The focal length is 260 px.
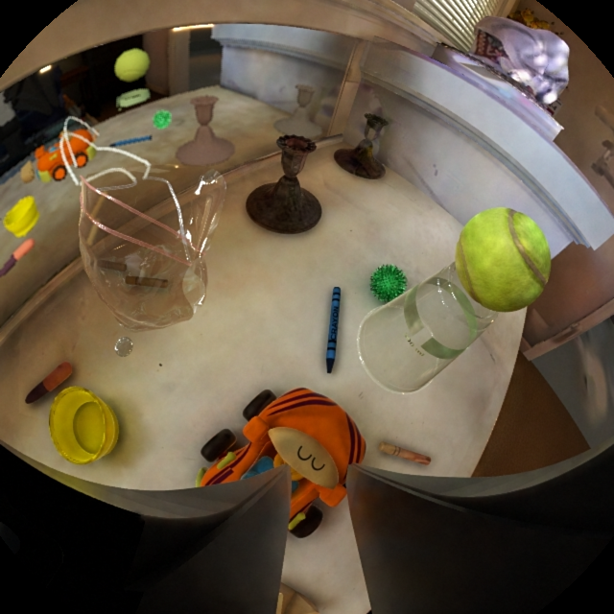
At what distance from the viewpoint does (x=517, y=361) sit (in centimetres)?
137.9

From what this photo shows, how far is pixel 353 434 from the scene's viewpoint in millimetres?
154

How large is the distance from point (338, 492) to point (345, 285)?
19.5 centimetres

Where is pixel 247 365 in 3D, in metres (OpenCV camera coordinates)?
(-0.049, 0.048, 0.212)

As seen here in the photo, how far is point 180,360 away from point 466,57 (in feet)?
2.10

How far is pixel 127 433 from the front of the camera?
0.16 m

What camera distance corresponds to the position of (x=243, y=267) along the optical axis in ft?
0.84

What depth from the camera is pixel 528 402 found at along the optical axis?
124.3 centimetres

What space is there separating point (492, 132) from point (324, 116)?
0.26m

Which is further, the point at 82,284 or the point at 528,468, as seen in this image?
the point at 528,468

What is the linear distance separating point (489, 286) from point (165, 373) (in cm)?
23.7

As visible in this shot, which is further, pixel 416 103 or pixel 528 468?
pixel 528 468

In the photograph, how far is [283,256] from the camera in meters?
0.27

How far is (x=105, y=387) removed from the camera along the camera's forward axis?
6.81 inches

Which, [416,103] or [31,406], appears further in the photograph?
[416,103]

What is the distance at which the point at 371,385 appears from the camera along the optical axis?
0.737ft

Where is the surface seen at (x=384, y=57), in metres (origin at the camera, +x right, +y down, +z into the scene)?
(0.116, -0.375, 0.257)
